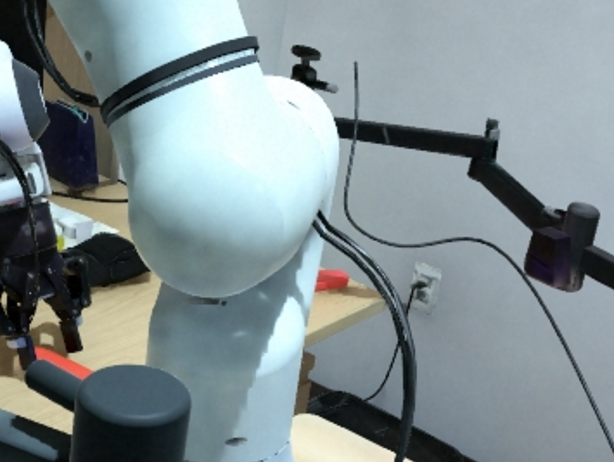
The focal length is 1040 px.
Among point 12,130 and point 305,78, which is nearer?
point 12,130

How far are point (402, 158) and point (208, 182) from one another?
5.827 ft

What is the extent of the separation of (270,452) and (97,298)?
67.6cm

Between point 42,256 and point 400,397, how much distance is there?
4.788ft

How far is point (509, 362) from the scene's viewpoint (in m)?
2.268

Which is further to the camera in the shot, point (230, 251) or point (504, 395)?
point (504, 395)

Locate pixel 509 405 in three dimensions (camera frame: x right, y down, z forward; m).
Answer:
(0.444, 0.383, 2.289)

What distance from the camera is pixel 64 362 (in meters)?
1.149

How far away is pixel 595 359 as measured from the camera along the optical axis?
7.040ft

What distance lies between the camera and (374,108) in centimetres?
234.1

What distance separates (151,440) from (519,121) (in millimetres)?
1881

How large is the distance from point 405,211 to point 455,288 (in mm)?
205

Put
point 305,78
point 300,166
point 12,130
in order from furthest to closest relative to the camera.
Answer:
point 305,78 > point 12,130 > point 300,166

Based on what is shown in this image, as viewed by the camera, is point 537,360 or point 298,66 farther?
point 537,360

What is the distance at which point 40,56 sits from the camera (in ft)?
2.670

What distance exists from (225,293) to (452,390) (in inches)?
72.18

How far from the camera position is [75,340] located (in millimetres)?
1164

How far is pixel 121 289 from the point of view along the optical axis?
1390 millimetres

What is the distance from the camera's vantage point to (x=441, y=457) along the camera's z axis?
215.5cm

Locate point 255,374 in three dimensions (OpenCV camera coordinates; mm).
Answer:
(-35, 96, 694)

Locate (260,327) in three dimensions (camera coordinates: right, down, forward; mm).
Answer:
(-32, 66, 704)

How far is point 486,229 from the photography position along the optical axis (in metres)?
2.234

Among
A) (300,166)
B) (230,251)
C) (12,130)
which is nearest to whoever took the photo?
(230,251)
